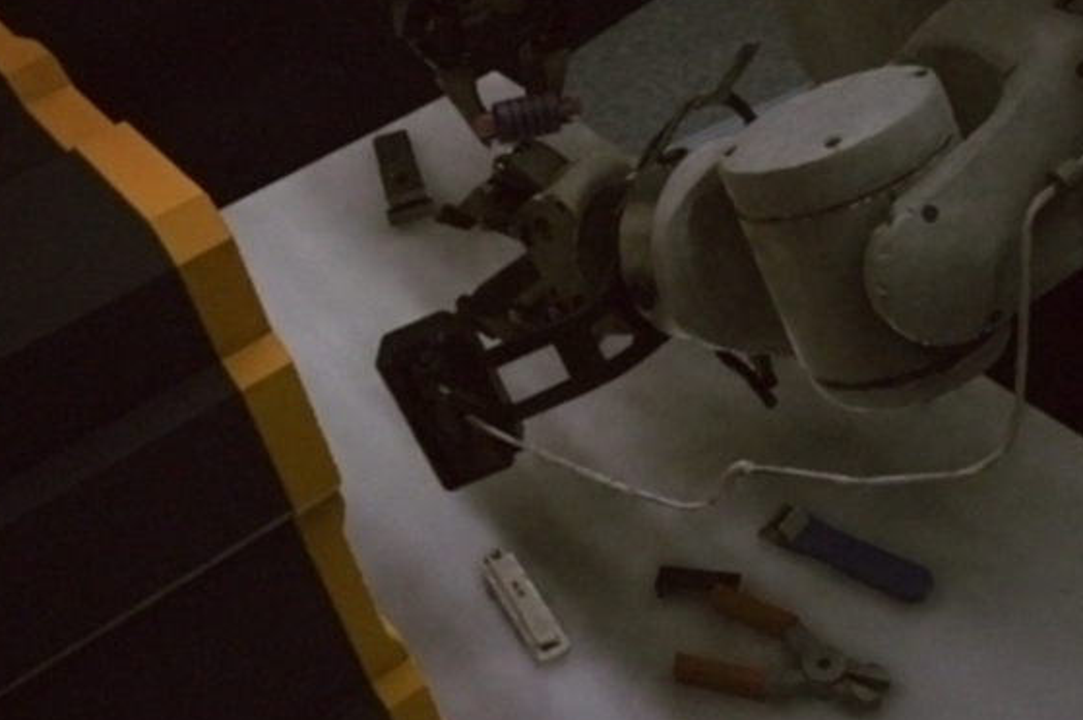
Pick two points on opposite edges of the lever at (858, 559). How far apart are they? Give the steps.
Actual size ~ 8.5 cm
Endpoints: (771, 518), (929, 594)
Apparent size = sqrt((929 - 771)**2 + (594 - 518)**2) = 175 px
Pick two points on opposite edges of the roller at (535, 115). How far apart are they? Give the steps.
Actual size ~ 4.2 cm
Endpoints: (494, 124), (571, 108)
Apparent size = sqrt((571 - 494)**2 + (124 - 108)**2) = 79 px
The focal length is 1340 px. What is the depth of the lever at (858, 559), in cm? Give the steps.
Depth = focal length * actual size / apparent size = 1340 * 8.5 / 175 = 65.1 cm
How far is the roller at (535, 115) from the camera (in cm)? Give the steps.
Depth = focal length * actual size / apparent size = 1340 * 4.2 / 79 = 71.2 cm
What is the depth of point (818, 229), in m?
0.423
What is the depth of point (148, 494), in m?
0.368
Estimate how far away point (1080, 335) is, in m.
1.052
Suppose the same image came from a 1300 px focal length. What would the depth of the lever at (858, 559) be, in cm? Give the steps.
Depth = focal length * actual size / apparent size = 1300 * 8.5 / 175 = 63.1 cm
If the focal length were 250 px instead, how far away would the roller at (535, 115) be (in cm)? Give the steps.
Depth = focal length * actual size / apparent size = 250 * 4.2 / 79 = 13.3 cm
